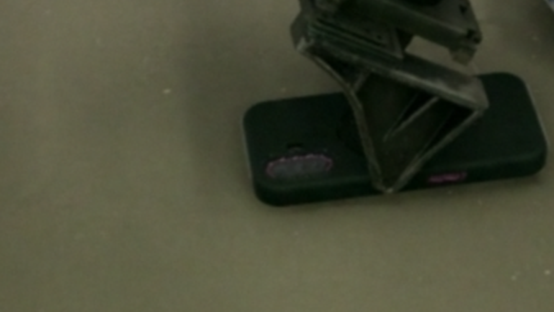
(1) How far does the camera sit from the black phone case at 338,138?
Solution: 104.1 cm
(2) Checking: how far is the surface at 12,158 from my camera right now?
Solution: 105.7 cm
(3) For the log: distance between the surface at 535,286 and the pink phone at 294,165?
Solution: 13.8 cm
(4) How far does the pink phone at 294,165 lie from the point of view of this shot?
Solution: 102.7 cm
